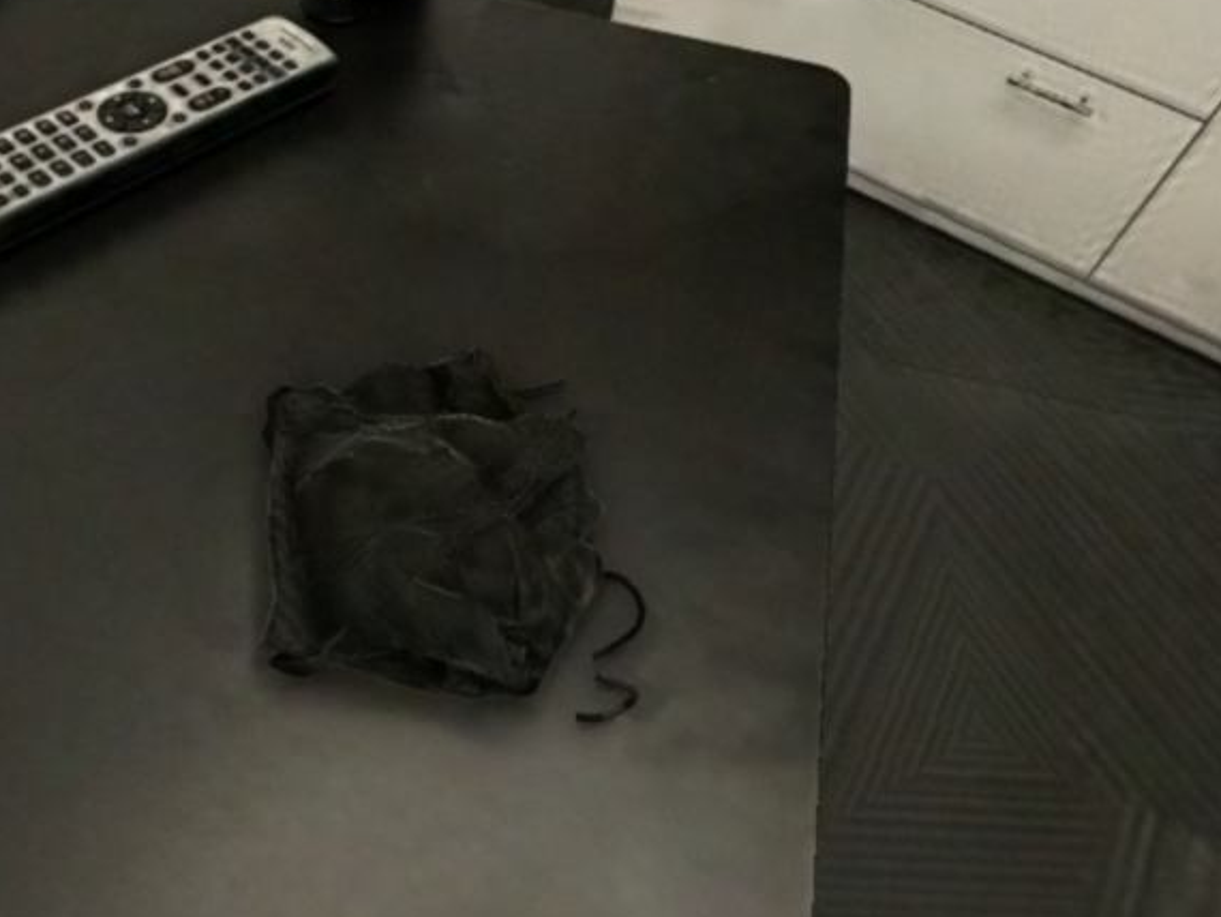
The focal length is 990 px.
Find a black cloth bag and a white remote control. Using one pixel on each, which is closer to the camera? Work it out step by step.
Black cloth bag: pixel (474, 600), depth ≈ 29.8 cm
White remote control: pixel (129, 142), depth ≈ 42.2 cm
Compare the depths: 29.8 < 42.2
Answer: black cloth bag
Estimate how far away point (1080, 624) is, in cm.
131.5
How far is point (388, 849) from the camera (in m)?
0.28
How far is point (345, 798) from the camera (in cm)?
29.0
